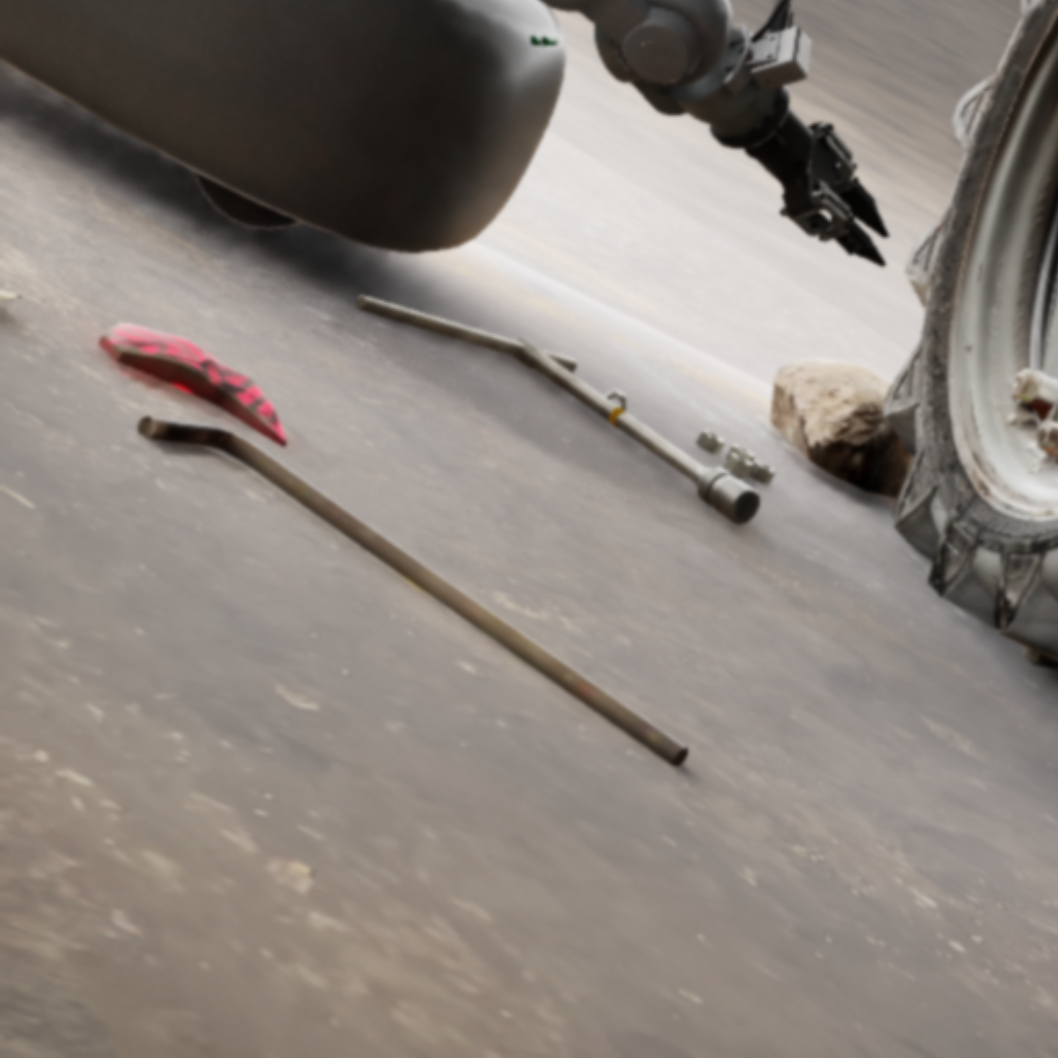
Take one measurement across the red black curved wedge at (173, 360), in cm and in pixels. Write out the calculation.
Actual span ≈ 13.1 cm
Opposite edges: (111, 328), (277, 414)
Apparent span = √((277 − 111)² + (414 − 328)²) = 187 px
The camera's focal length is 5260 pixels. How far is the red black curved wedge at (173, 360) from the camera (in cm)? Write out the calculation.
Distance = focal length × actual span / apparent span = 5260 × 13.1 / 187 = 368.5 cm
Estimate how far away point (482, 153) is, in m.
4.310
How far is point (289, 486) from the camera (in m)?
3.519
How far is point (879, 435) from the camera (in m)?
4.644
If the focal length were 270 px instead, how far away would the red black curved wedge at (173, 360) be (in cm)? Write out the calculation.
Distance = focal length × actual span / apparent span = 270 × 13.1 / 187 = 18.9 cm
